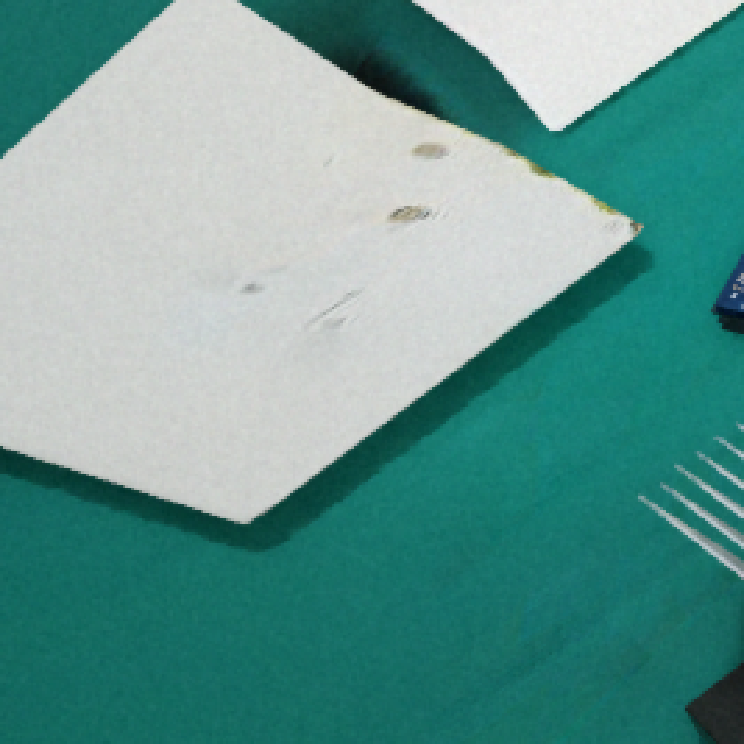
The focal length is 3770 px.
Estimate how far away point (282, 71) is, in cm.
241.5
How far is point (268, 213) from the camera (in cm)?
233.8
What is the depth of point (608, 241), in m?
2.264
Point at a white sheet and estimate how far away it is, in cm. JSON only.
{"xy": [257, 252], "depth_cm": 231.9}
